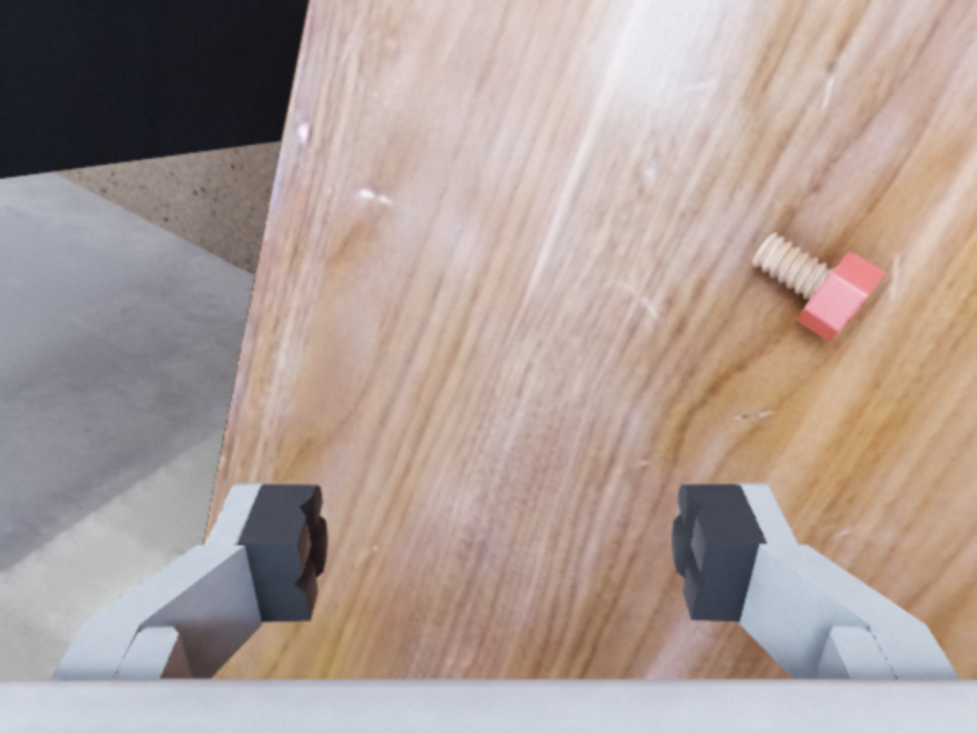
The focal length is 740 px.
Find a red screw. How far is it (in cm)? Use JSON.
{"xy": [840, 297], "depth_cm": 21.5}
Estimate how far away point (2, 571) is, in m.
0.697
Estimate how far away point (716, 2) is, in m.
0.219
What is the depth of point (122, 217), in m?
1.376
